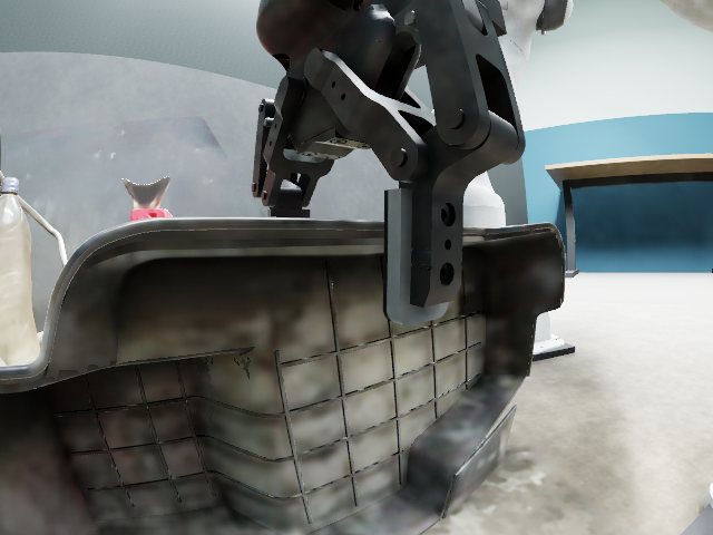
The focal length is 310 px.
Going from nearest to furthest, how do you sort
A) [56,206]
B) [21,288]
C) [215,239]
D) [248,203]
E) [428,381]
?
1. [215,239]
2. [428,381]
3. [21,288]
4. [56,206]
5. [248,203]

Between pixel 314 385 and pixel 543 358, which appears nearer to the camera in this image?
pixel 314 385

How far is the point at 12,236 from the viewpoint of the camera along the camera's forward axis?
0.702ft

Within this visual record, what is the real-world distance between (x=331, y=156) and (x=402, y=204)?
0.067 m

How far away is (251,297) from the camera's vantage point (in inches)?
4.65

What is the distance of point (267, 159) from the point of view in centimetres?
13.8

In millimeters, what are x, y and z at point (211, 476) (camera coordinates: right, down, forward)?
(-82, 118, 136)

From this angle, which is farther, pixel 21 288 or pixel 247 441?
pixel 21 288

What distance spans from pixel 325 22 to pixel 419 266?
0.103 metres

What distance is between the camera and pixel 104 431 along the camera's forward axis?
10.7 centimetres

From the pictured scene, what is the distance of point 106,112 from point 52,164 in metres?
0.158

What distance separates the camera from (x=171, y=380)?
132 millimetres

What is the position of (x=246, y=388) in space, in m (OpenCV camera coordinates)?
(-0.048, 0.053, 0.123)

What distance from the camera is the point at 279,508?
11.9cm

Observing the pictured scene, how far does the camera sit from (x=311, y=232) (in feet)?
0.302

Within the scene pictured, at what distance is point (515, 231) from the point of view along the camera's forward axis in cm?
14.5

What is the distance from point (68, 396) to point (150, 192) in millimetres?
430
